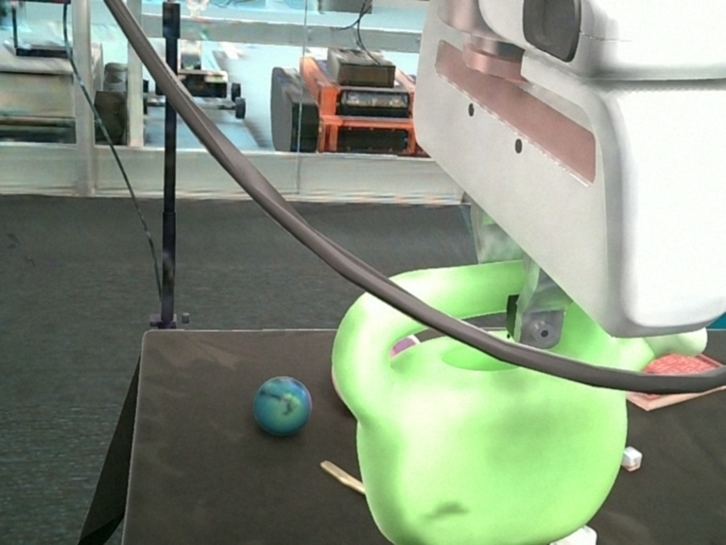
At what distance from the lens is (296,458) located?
93.4 centimetres

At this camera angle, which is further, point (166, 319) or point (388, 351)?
point (166, 319)

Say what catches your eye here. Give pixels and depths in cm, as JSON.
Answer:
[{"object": "gold fork", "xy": [326, 464], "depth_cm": 92.5}, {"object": "blue green ball", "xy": [281, 417], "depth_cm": 93.5}]

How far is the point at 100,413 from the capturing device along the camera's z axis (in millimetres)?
1960

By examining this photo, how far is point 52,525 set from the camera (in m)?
1.621

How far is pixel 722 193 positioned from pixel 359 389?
0.160 meters

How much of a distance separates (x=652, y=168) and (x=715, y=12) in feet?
0.139

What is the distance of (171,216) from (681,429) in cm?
66.9

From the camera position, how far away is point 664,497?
36.66 inches

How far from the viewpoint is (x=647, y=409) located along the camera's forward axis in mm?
1090

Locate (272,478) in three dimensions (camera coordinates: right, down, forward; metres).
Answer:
(-0.091, 0.207, 0.900)

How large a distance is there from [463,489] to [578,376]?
0.185m

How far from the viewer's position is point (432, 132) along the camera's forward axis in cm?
39.3

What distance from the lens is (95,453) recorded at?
5.997ft

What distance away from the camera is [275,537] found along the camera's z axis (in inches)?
32.26

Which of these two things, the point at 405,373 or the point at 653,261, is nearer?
the point at 653,261

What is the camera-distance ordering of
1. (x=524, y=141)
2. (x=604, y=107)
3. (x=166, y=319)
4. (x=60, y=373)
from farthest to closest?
(x=60, y=373) → (x=166, y=319) → (x=524, y=141) → (x=604, y=107)

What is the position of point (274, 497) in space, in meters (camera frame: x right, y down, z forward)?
(-0.087, 0.220, 0.873)
